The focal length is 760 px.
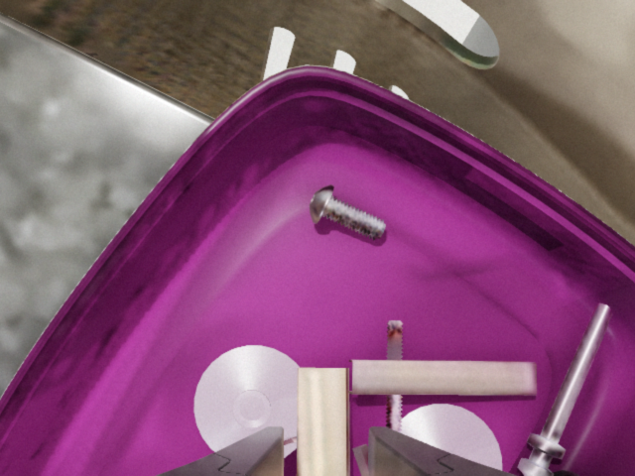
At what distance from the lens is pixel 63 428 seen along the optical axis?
0.619ft

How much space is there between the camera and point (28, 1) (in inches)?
11.20

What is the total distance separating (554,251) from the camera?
0.617 ft

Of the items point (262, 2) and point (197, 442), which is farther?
point (262, 2)

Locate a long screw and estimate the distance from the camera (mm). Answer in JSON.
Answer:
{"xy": [394, 342], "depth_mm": 189}

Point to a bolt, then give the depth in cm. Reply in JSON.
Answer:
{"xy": [377, 227], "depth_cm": 18.9}

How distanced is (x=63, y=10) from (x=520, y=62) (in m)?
0.17

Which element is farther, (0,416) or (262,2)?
(262,2)

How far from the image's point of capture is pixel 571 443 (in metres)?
0.19

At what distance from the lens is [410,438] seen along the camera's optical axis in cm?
16.3

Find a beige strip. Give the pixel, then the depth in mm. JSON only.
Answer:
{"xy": [321, 398], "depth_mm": 185}

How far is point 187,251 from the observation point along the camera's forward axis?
19.3 centimetres

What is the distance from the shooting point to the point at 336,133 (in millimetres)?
193

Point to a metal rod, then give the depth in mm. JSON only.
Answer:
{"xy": [583, 358], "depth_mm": 189}

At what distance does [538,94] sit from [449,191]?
0.06m

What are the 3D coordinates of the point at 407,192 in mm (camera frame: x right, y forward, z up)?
(23, 197, 12)

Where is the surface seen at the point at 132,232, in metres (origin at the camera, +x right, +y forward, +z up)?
(-0.041, 0.169, 0.001)

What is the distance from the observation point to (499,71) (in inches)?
9.27

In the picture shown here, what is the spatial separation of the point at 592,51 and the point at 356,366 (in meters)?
0.10

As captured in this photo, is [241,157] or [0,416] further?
[241,157]

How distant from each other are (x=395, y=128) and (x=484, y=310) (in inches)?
2.07
